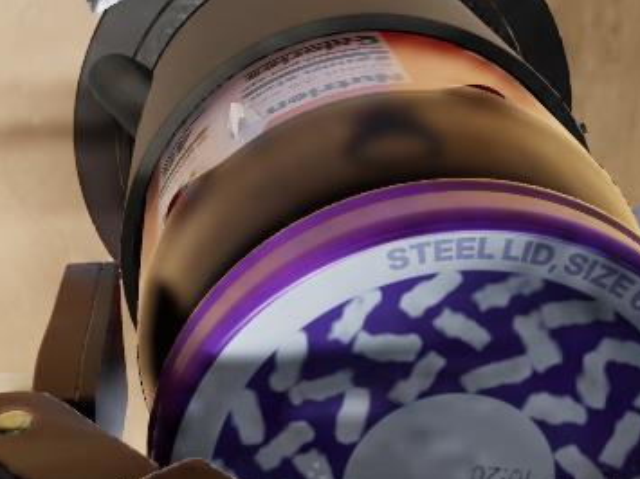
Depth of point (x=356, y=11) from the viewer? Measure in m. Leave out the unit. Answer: 0.178
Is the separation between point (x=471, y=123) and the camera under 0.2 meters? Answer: Yep.
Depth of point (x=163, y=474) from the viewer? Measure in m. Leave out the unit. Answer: 0.096
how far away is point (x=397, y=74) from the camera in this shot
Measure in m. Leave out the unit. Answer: 0.154
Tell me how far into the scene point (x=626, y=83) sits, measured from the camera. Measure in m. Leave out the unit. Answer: 0.256
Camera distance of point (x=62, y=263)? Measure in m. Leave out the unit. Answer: 0.257
